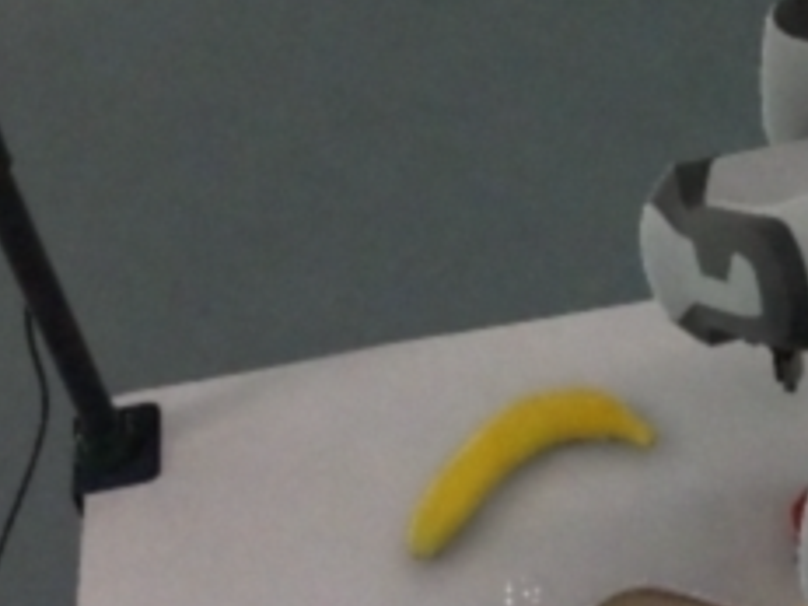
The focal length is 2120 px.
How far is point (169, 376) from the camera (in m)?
2.626
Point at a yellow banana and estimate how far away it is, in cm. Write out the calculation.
Pixel: (603, 411)
Opposite edges: (419, 505), (623, 406)
Apparent span = √((623 − 419)² + (505 − 406)²) = 227 px
Physical span ≈ 16.5 cm
Depth = focal length × physical span / apparent span = 2120 × 16.5 / 227 = 154.1 cm
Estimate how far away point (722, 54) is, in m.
2.962
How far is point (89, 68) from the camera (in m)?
3.037
